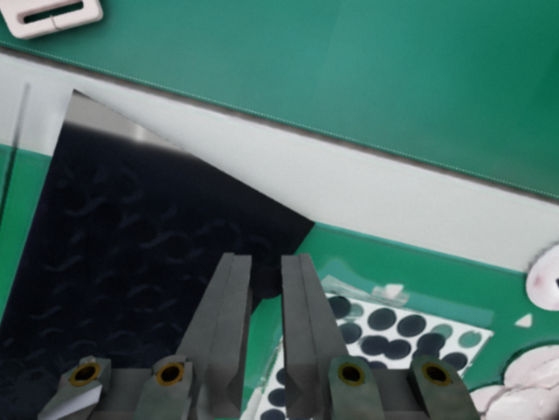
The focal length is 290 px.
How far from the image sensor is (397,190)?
0.151 meters

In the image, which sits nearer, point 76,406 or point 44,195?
point 76,406

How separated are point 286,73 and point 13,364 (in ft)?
0.803

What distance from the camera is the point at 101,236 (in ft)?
0.497

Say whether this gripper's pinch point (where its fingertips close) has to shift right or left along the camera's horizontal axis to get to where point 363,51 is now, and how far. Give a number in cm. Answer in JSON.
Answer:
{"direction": "right", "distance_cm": 4.4}

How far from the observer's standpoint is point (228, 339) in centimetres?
8.2

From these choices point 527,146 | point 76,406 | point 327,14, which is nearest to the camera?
point 76,406

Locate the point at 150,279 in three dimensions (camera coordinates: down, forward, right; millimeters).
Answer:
(40, 162, -73)

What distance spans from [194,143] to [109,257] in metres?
0.080

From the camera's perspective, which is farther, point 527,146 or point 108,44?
point 527,146

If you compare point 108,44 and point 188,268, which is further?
point 188,268

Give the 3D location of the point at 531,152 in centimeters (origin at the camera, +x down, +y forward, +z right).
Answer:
(-2.9, 15.0, 12.8)

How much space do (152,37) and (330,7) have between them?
0.260ft

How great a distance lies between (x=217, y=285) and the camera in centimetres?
10.4

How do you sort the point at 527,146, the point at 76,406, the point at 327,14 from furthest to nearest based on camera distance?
the point at 527,146 → the point at 327,14 → the point at 76,406

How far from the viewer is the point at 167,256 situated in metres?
0.157

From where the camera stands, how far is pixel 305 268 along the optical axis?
0.115 meters

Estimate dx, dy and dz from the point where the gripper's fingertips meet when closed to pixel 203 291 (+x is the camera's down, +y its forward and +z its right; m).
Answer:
(0.017, 0.038, -0.039)

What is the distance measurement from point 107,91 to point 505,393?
0.300 metres

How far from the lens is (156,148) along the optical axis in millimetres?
136

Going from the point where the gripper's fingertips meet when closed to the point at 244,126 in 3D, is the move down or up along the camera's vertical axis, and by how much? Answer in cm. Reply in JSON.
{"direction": "up", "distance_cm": 7.0}

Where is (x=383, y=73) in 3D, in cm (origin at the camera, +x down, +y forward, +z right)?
(-6.3, 13.5, 4.8)

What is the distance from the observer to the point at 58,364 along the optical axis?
0.184m

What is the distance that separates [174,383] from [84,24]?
0.144 metres

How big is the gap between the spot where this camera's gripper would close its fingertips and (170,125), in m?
0.085

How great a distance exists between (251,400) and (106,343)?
0.105 meters

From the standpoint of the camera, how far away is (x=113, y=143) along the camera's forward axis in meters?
0.134
